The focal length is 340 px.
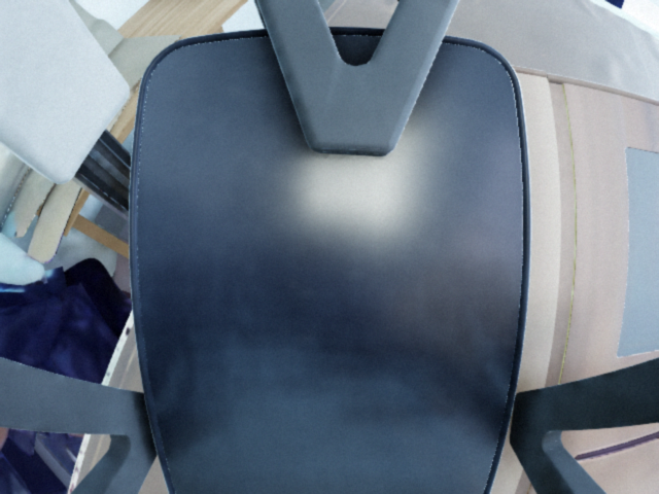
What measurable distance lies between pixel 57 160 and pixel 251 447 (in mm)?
426

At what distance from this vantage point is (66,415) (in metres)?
0.039

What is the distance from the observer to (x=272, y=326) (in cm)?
5.9

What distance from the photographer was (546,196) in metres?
0.068

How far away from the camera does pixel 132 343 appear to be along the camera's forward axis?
300 mm

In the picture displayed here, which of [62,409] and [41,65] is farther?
[41,65]

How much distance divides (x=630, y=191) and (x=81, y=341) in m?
1.126

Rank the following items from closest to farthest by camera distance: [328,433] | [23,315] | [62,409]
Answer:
1. [62,409]
2. [328,433]
3. [23,315]

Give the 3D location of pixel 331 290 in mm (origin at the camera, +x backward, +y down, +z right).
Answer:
(-59, 8, 0)

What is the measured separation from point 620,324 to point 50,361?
1166mm

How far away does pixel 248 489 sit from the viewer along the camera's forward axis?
0.061 meters

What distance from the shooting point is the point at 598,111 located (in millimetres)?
64

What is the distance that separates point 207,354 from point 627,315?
10.4cm

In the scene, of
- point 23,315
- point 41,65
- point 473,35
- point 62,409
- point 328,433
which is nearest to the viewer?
point 62,409

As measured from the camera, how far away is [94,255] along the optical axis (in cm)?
120.7

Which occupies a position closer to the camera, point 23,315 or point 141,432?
point 141,432

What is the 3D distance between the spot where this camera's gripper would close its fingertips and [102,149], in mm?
621

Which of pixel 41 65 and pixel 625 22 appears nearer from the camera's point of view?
pixel 41 65

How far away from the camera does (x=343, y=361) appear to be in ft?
0.195

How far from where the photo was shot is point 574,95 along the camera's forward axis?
0.065m

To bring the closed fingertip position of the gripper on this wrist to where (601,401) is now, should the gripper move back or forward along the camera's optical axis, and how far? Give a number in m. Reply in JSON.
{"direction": "back", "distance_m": 0.029}

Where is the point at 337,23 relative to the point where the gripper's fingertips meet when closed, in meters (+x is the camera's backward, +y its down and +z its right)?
(-0.363, -0.380, 0.010)

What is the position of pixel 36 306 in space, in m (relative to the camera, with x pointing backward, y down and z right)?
(-0.688, 0.165, -0.816)

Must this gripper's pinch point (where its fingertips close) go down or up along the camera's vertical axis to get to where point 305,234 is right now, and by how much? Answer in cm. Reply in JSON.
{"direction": "up", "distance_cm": 4.6}

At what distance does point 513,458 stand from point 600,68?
1.969ft

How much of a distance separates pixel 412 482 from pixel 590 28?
750 millimetres

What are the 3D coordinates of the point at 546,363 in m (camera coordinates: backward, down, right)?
(-0.069, 0.029, 0.054)
